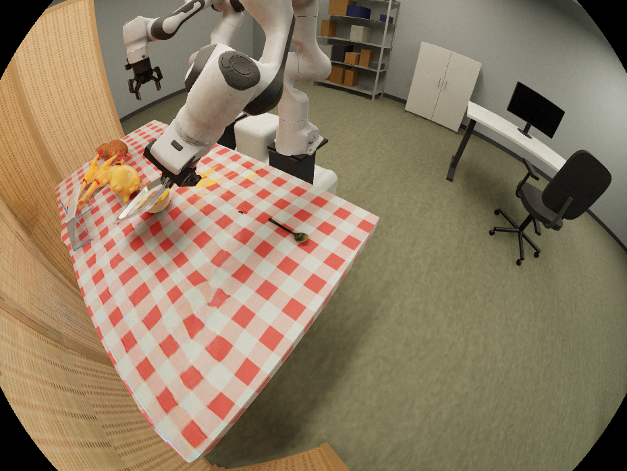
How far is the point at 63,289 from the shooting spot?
679mm

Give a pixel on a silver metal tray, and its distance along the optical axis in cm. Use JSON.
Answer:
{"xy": [142, 205], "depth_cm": 51.8}

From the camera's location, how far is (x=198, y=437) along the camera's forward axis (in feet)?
1.04

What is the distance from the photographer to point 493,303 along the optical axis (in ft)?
4.28

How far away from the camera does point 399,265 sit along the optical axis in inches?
57.99

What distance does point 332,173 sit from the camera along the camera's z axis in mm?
1408

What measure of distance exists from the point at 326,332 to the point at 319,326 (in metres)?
0.05

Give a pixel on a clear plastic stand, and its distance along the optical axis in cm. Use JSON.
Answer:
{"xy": [79, 205], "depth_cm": 61.5}

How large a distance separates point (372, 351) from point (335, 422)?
41.2cm

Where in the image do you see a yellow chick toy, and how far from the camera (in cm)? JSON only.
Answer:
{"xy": [127, 184], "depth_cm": 66.8}

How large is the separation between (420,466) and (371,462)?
10.55 inches

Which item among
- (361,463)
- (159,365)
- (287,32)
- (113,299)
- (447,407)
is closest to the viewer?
(287,32)

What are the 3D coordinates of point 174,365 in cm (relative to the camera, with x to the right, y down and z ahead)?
(-29.8, 27.9, 40.5)

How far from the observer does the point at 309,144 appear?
2.989ft

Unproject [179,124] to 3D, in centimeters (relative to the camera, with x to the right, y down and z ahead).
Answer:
(-20.9, -17.1, 30.7)

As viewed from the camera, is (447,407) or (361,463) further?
(447,407)

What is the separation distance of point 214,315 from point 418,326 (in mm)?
1143

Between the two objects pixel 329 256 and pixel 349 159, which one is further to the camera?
pixel 349 159

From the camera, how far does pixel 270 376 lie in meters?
0.46

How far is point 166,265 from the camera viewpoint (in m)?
0.56
